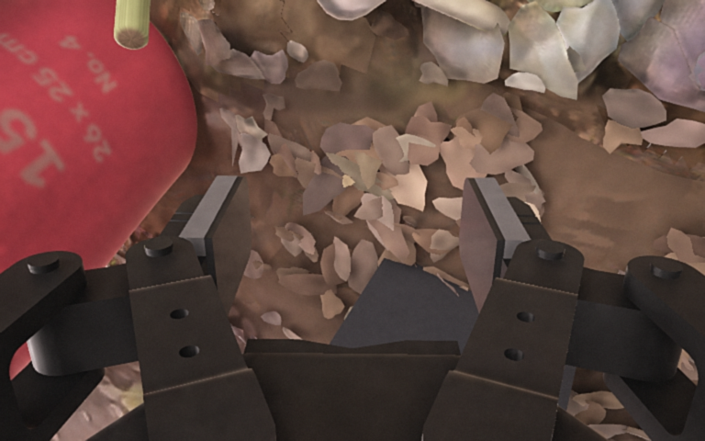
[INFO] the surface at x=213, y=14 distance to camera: 36.9 cm
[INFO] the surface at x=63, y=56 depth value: 33.9 cm
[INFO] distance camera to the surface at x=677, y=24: 25.9 cm
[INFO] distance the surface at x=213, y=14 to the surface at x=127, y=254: 29.3 cm
